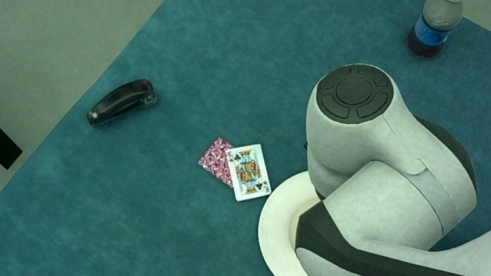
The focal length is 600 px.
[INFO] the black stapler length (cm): 11
